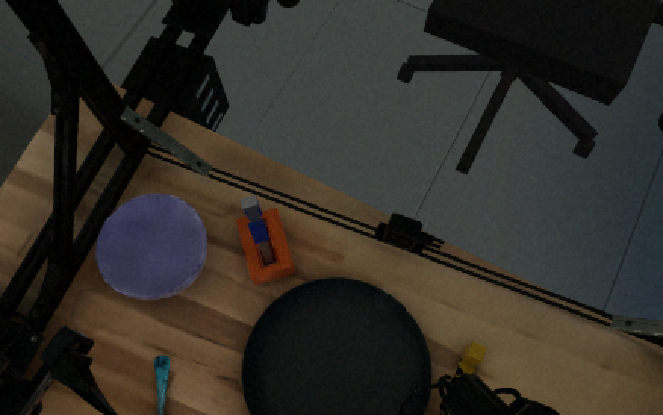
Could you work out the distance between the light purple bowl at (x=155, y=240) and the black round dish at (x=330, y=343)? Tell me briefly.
Close to 11.9 inches.
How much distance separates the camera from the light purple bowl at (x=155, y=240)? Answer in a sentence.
The light purple bowl at (x=155, y=240) sits about 31.1 inches away.
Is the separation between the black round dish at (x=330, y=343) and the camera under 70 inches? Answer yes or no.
yes
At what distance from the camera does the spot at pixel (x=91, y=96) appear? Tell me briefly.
Roughly 26.8 inches.
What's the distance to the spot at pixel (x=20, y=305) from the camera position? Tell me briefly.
Around 30.0 inches.
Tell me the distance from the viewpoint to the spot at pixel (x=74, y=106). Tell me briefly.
Maybe 26.0 inches.
